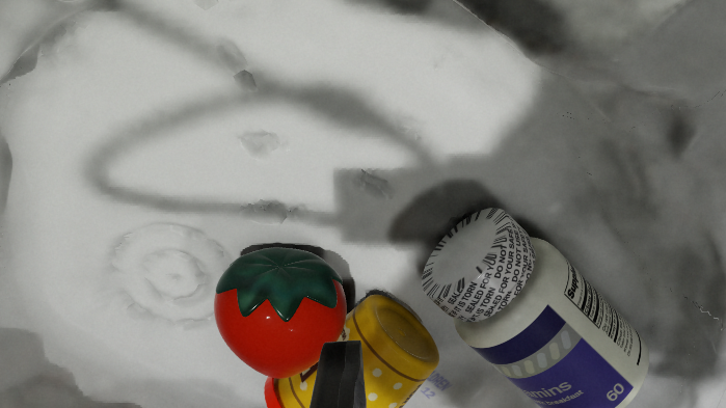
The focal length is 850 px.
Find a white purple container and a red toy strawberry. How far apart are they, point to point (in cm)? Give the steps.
White purple container: pixel (556, 308), depth ≈ 28.7 cm
Red toy strawberry: pixel (295, 316), depth ≈ 28.4 cm
Difference in the image plane ≈ 8.8 cm
Depth difference = 28.7 - 28.4 = 0.3 cm
Distance = √(difference in the image plane² + depth difference²) = √(8.8² + 0.3²) = 8.8 cm
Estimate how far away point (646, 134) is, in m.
0.239
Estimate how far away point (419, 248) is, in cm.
31.5
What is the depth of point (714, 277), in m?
0.269
